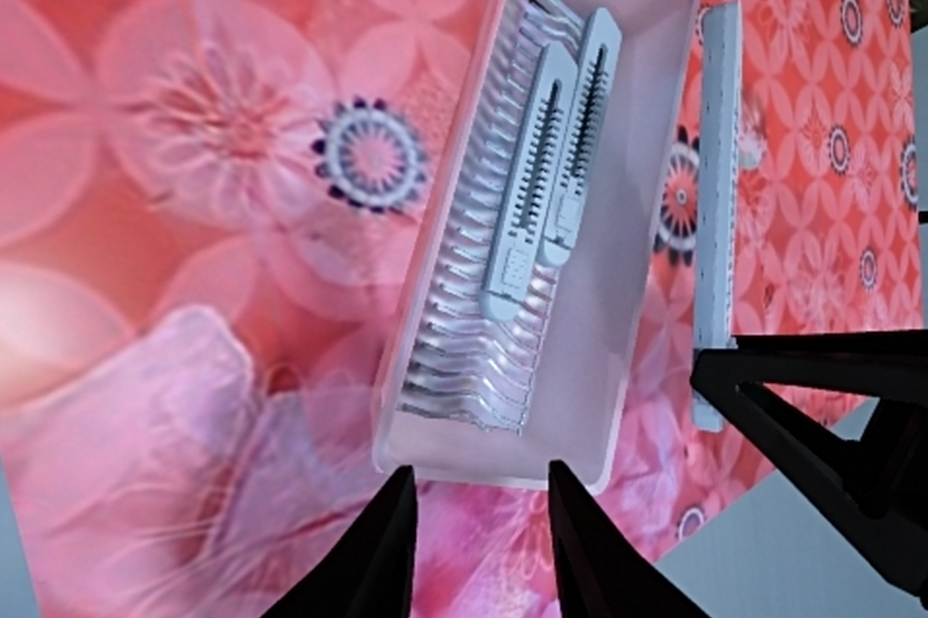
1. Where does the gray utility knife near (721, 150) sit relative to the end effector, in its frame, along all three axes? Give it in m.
right by 0.082 m, up by 0.060 m, forward by 0.087 m
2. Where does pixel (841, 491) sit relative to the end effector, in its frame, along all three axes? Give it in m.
right by 0.108 m, down by 0.031 m, forward by 0.026 m
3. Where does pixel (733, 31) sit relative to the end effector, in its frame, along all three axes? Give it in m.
right by 0.083 m, up by 0.096 m, forward by 0.098 m
